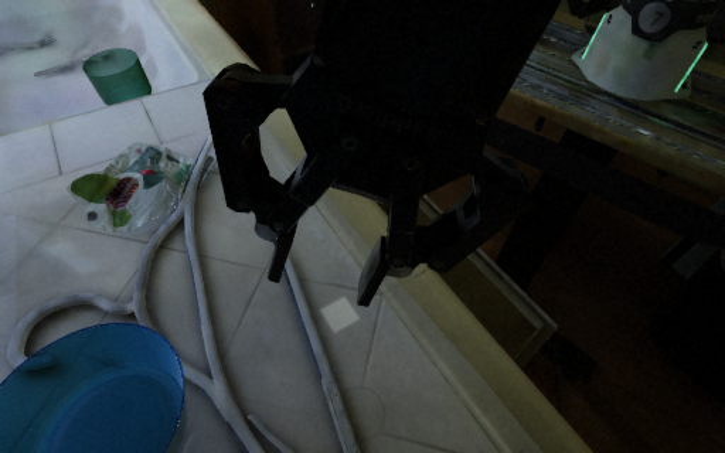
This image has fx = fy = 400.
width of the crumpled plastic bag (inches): 5.0
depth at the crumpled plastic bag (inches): 14.7
